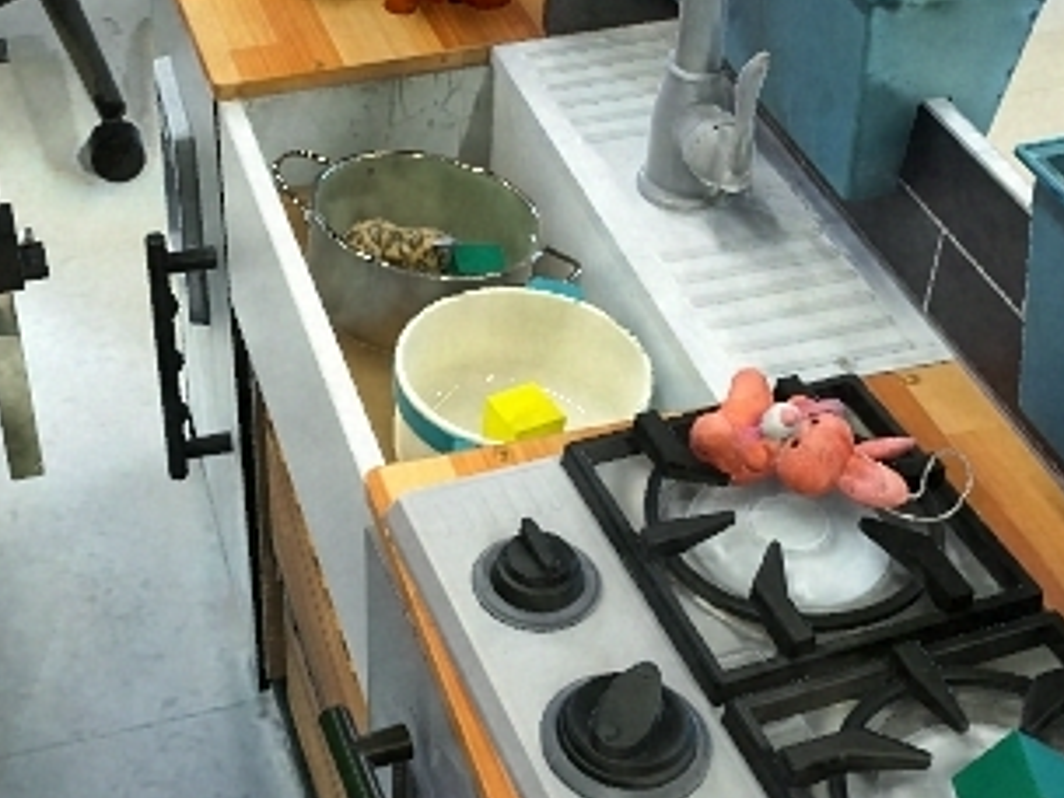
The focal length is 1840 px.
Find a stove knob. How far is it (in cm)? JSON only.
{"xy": [530, 558], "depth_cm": 70.5}
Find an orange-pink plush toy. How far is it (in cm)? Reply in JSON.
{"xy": [789, 442], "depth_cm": 72.2}
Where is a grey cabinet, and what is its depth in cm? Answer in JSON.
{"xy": [229, 397], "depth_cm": 125.6}
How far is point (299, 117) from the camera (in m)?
1.075
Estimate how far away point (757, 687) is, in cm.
66.6
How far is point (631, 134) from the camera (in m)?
0.998
